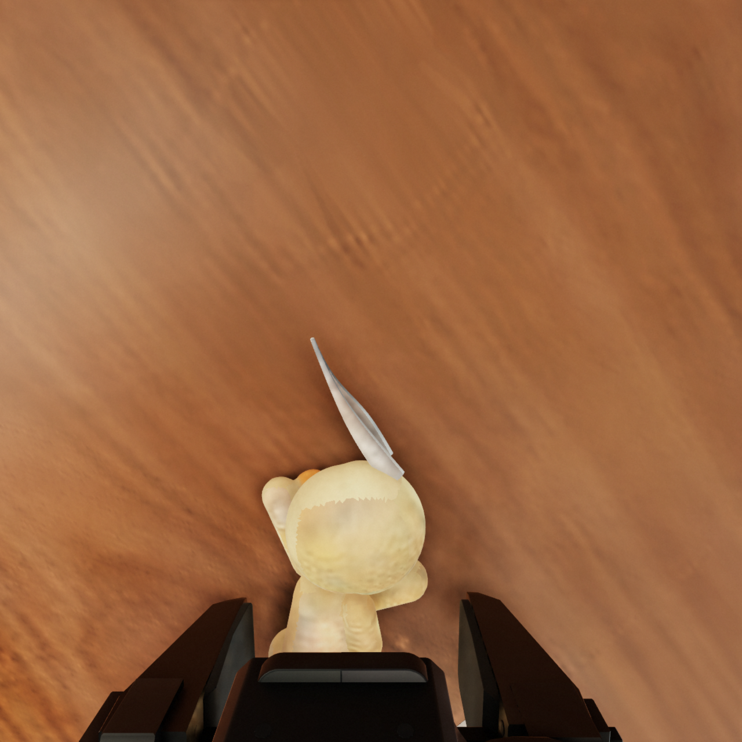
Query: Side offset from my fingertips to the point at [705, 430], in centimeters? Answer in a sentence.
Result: Measured left/right from the fingertips, the point at [705, 430] sits 9 cm to the right.
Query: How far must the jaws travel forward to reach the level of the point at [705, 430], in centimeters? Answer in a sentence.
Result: Projected onto the approach axis, the distance from the fingertips to the point at [705, 430] comes to 1 cm.
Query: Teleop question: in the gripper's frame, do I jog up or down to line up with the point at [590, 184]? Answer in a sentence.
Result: For pointing at the point at [590, 184], the required vertical shift in the end effector's frame is up.
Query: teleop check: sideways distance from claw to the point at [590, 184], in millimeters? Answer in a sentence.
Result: Relative to the jaws, the side-to-side position of the point at [590, 184] is 58 mm to the right.
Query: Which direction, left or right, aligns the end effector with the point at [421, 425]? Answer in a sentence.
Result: In the photo, the point at [421, 425] is found to the right of the gripper.
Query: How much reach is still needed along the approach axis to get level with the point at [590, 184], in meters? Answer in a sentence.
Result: The remaining forward travel before the fingers are even with the point at [590, 184] is 0.01 m.
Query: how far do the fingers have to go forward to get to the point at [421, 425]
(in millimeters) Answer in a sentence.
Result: Ignoring sideways offset, the point at [421, 425] is ahead of the fingertips along the gripper's pointing direction by 9 mm.
